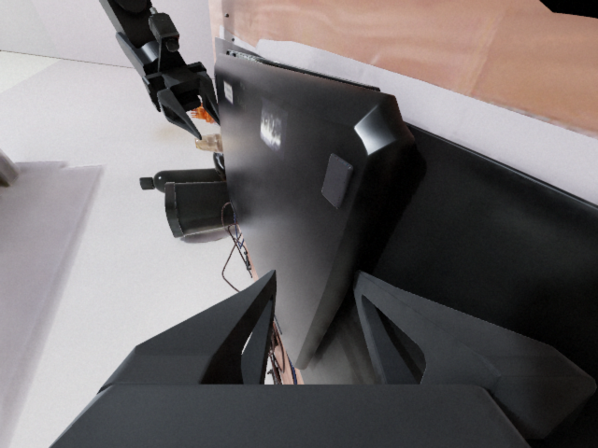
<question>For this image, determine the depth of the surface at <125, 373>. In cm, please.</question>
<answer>3.5</answer>
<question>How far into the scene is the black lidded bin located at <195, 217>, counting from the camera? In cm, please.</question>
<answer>56.7</answer>
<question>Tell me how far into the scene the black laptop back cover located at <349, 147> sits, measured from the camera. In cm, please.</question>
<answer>7.4</answer>
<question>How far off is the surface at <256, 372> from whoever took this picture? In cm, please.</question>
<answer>7.9</answer>
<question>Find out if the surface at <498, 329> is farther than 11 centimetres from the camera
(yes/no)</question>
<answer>No.</answer>
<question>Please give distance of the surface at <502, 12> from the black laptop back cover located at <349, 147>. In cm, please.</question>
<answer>4.9</answer>
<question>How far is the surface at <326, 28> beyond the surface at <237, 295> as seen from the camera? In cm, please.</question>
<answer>4.2</answer>
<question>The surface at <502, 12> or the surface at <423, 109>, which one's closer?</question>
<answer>surface at <502, 12></answer>
